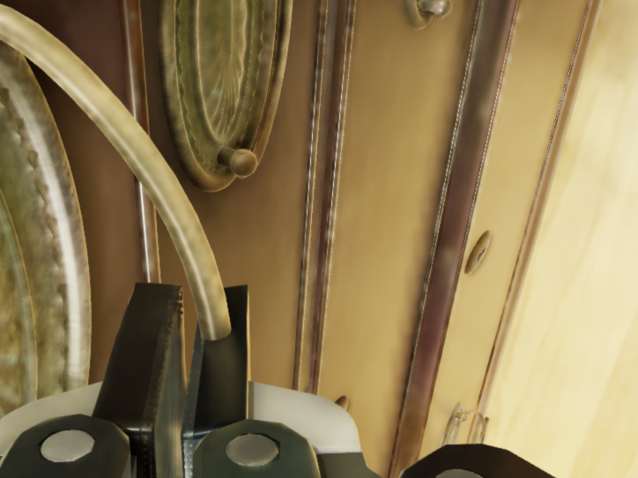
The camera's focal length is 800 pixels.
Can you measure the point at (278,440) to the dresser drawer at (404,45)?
~0.298 m.

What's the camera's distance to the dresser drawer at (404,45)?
~0.352 m.

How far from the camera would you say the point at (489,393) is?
~0.886 m.

